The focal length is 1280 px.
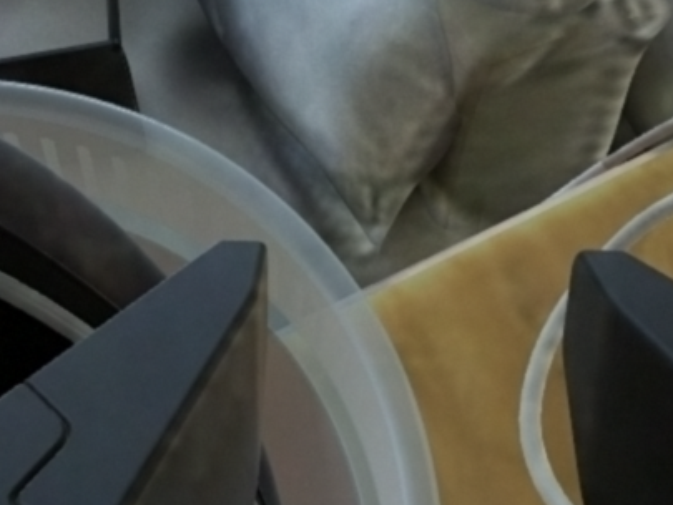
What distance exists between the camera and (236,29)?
1.027m

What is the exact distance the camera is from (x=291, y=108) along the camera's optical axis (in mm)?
994

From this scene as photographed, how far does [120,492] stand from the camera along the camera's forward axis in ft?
0.206

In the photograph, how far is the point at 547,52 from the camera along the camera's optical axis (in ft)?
2.767

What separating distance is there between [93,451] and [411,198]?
3.095ft

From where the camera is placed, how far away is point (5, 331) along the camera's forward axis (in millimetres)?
189

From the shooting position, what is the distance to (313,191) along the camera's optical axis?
995mm

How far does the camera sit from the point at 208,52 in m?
1.067

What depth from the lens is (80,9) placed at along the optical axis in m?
1.092

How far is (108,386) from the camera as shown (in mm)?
76

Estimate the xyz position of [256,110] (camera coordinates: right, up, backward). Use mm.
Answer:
(-64, 115, -1031)

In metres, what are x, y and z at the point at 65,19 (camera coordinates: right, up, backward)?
(-0.230, 0.198, -1.086)

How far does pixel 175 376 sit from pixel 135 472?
0.013 metres

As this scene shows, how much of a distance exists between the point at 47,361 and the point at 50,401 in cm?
12.4

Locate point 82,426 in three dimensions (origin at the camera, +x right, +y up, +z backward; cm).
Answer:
(-1.4, -1.0, -7.0)

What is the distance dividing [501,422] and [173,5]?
867 millimetres
